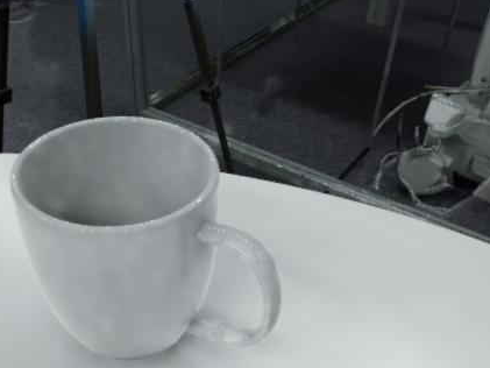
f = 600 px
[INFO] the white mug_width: 3 in
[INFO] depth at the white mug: 10 in
